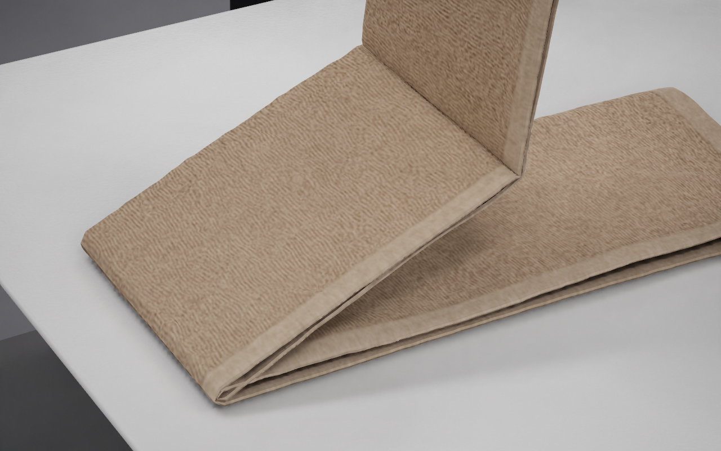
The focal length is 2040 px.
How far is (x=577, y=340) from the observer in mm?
1091

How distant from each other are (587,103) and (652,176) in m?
0.122

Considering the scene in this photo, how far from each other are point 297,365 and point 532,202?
0.212 m

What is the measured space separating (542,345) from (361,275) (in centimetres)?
11.2

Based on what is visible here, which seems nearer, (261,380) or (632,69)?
(261,380)

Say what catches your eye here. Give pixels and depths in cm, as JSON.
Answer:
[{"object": "long beige towel", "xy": [518, 215], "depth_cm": 117.7}]

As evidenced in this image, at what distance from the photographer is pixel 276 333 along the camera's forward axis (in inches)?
40.78

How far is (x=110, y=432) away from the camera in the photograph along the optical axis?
7.477 feet

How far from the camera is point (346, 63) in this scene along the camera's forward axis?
3.811ft

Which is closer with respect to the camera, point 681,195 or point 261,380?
point 261,380

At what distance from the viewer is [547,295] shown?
112.0 cm

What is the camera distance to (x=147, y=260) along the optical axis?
3.635 feet

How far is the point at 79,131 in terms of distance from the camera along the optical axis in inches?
50.21

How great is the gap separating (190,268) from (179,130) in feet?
0.672

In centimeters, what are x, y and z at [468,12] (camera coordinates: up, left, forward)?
(11.1, -5.7, 106.8)

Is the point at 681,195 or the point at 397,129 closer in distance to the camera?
the point at 397,129

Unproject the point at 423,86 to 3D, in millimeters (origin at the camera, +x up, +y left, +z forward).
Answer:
(76, -35, 1116)

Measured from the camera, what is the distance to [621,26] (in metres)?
1.416
